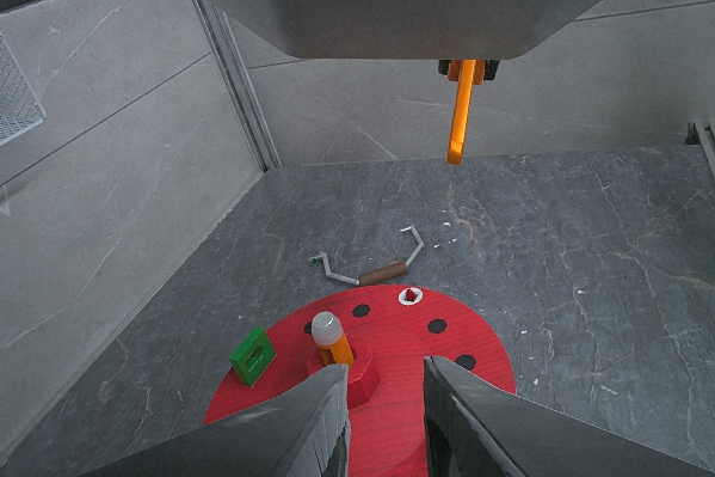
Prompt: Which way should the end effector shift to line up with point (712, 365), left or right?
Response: Right

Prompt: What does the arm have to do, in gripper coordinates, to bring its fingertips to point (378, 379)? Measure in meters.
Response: 0.003 m to the left, 0.076 m down, 0.133 m forward

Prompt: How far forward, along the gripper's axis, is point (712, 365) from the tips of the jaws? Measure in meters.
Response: 0.304 m

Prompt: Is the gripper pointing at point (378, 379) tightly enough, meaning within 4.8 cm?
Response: No

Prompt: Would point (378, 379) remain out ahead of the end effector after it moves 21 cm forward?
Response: No

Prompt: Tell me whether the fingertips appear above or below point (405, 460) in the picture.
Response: Above

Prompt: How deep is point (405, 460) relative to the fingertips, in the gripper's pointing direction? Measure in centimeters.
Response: 10.1 cm

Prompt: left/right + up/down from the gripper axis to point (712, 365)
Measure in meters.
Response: 0.279 m to the right, 0.165 m down

